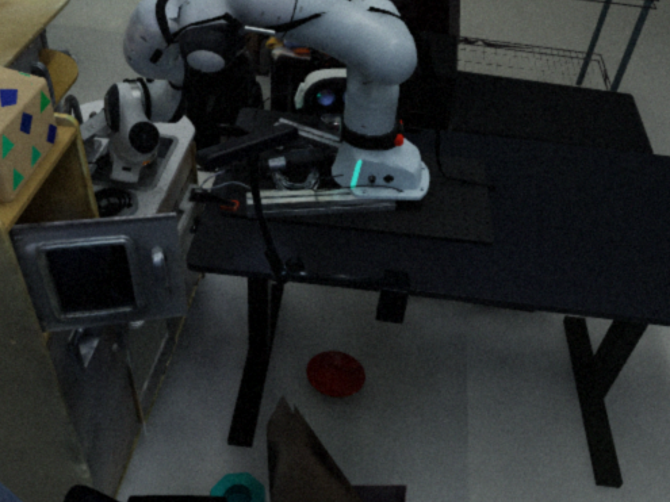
What distance is the toy kitchen door at [141, 249] from the camera at (meters)? Answer in JSON.
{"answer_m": 1.1}
Report the point-to-point distance between pixel [444, 420] and pixel [153, 269]. In meters, please. Answer in JSON.
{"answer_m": 1.2}
Could you figure out which of pixel [153, 269] and pixel [493, 449] is farther away? Answer in JSON.
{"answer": "pixel [493, 449]"}
what is distance of pixel [444, 420] to the camera
In meters, please. Answer in JSON.
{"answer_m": 2.0}
Assess if pixel [525, 134] is at a larger distance from the camera than pixel [372, 498]. Answer in JSON.
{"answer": true}
